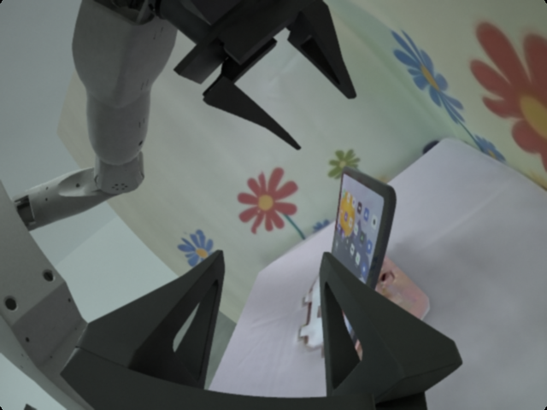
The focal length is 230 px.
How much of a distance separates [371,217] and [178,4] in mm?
220

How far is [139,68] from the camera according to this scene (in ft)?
0.596

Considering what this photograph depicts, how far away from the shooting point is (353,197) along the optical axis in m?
0.236

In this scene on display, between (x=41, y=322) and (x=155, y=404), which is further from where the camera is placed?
(x=41, y=322)

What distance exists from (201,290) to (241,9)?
15.4cm

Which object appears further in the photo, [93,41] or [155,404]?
[93,41]

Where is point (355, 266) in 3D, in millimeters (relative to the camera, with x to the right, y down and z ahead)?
(80, 61, 214)

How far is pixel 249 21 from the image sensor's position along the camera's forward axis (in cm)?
11.3

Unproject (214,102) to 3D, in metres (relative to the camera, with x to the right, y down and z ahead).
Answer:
(-0.036, -0.062, 0.129)

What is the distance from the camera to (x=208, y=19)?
0.069 meters

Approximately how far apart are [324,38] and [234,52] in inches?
2.35

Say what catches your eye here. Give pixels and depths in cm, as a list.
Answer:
- small tablet [371,235]: 18.2 cm

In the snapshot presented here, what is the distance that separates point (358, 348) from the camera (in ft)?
0.728

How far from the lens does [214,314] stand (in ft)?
0.321

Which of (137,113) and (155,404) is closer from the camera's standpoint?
(155,404)

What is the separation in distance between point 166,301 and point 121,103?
0.808 feet

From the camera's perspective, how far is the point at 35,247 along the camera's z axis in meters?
0.315

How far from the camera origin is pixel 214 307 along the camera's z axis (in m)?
0.098
